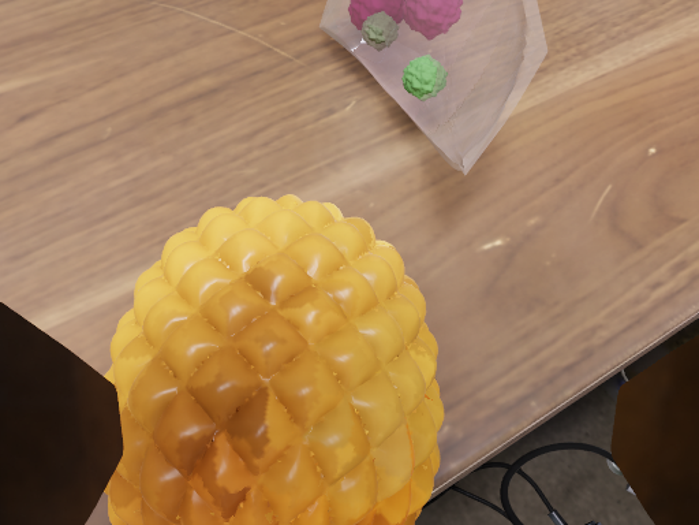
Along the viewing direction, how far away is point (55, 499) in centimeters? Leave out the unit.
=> 8.2
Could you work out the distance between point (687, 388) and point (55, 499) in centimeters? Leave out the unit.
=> 7.6
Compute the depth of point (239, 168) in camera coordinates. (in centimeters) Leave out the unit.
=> 26.9
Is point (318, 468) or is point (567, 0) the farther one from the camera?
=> point (567, 0)
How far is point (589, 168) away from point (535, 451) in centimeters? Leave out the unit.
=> 44.5
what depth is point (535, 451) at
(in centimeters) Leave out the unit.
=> 66.6
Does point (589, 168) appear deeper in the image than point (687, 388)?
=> yep
